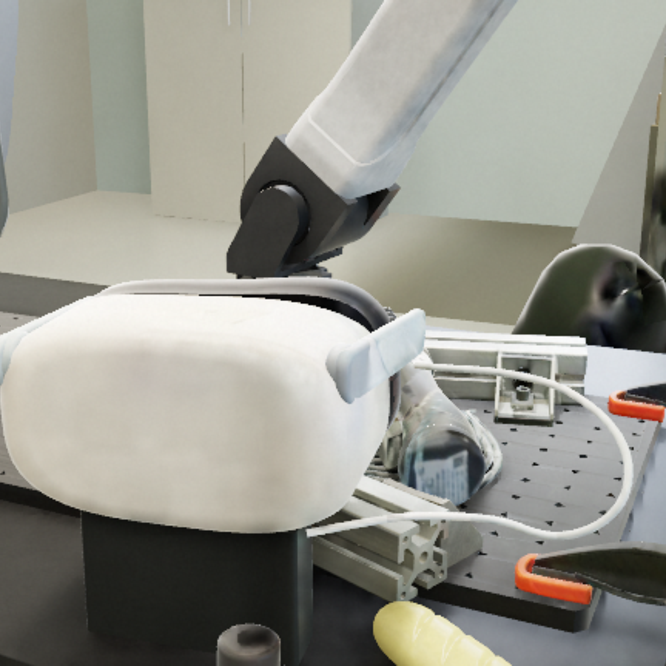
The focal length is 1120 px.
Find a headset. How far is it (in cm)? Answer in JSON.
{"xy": [279, 370], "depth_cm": 47.1}
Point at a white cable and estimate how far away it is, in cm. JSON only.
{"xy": [523, 528], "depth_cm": 49.4}
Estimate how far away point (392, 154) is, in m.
0.648
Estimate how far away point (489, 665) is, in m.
0.486
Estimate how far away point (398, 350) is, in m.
0.531
